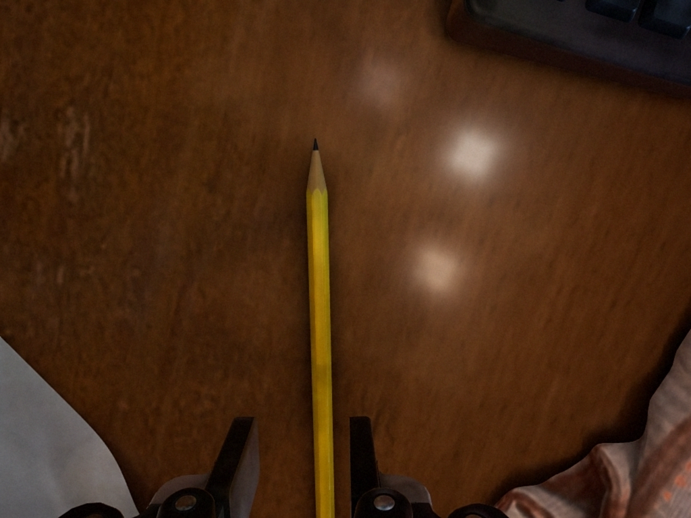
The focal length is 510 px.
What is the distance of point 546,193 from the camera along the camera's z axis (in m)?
0.190

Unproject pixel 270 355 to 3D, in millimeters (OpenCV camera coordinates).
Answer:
(-30, 39, 205)

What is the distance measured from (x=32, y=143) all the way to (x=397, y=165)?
0.135 m

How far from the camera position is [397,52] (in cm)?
18.1

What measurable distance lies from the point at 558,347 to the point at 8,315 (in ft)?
0.717

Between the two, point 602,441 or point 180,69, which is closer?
point 180,69

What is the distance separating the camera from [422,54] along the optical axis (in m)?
0.181

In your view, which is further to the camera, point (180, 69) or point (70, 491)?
point (70, 491)

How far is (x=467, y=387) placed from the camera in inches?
8.13

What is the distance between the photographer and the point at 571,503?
0.660 ft

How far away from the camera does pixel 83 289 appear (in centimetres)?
20.0

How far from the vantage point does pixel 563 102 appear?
183 mm

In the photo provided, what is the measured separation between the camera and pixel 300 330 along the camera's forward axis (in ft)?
0.664

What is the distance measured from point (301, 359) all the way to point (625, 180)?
0.141m

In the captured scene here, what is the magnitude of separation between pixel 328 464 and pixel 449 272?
9.2 cm

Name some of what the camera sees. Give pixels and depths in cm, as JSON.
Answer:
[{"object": "yellow pencil", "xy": [318, 214], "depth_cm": 18.5}]

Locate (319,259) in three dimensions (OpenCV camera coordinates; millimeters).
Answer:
(-10, 0, 189)
